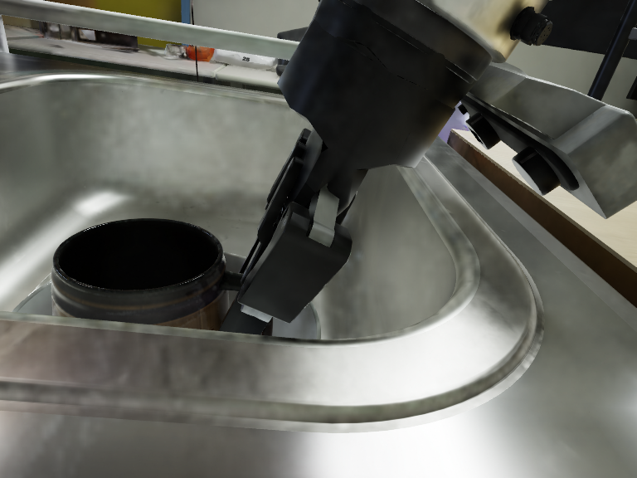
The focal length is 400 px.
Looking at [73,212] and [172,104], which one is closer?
[73,212]

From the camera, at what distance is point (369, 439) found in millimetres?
100

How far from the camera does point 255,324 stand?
217 millimetres

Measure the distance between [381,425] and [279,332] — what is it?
0.201 metres

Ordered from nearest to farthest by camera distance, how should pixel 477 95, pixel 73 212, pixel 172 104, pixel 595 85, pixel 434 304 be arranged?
pixel 477 95 → pixel 434 304 → pixel 73 212 → pixel 172 104 → pixel 595 85

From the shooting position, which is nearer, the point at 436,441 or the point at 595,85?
the point at 436,441

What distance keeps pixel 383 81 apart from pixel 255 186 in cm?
39.1

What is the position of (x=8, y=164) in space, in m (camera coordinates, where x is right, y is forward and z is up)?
(-0.277, 0.357, 0.066)

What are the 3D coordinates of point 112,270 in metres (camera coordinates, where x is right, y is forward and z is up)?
(-0.133, 0.258, -0.021)

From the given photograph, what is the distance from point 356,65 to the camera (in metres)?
0.148

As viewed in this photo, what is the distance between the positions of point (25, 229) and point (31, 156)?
72mm

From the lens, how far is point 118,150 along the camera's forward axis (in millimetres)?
485

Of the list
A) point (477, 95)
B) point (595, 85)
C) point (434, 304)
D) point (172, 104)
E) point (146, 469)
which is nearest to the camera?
point (146, 469)

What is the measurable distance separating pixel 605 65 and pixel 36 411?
117.0 centimetres

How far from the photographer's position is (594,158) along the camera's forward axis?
0.139m

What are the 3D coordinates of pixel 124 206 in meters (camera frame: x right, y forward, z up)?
(-0.238, 0.490, 0.040)

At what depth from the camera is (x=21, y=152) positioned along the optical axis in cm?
37.2

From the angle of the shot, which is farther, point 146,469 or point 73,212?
point 73,212

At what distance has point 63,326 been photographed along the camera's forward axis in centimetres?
11.4

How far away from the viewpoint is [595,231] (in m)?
0.238

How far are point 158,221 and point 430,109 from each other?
0.179 m

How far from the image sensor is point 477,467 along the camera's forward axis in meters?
0.098

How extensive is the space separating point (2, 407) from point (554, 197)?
31.8 cm
